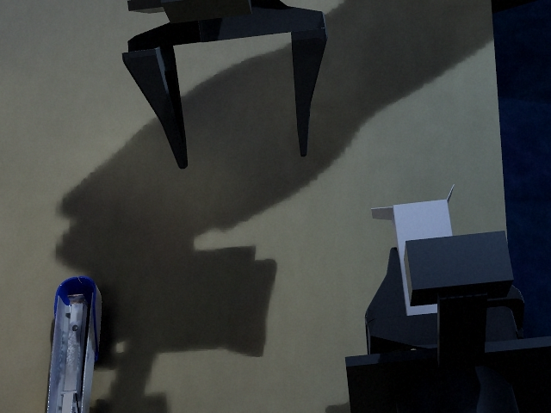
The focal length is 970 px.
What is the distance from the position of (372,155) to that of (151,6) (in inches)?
10.88

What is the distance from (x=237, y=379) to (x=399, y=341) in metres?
0.23

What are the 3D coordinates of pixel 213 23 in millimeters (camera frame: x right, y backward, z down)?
(-35, -547, -103)

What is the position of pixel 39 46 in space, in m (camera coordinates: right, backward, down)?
(-0.215, -0.885, -0.145)

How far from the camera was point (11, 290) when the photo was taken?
73.5 centimetres

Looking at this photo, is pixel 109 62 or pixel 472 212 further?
pixel 109 62

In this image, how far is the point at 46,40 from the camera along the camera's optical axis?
889 mm

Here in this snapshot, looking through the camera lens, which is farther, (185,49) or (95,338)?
(185,49)

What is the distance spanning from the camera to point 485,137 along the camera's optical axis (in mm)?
768

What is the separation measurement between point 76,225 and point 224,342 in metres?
0.16

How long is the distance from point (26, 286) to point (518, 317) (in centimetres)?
39.9

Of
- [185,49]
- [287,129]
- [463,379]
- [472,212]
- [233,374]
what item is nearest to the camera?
[463,379]

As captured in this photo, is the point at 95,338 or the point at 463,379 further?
the point at 95,338

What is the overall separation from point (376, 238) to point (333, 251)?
0.111 ft

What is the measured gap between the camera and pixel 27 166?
0.80 m

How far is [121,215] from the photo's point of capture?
2.506ft

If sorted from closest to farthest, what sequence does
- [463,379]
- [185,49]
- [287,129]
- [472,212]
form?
1. [463,379]
2. [472,212]
3. [287,129]
4. [185,49]

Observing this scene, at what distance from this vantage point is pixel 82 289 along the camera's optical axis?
2.346 ft

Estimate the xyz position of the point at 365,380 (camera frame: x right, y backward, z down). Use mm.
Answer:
(43, -466, 83)

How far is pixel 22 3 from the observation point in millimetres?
921

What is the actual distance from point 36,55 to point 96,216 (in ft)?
0.65

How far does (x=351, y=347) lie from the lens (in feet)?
2.22

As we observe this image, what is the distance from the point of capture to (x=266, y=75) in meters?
0.83
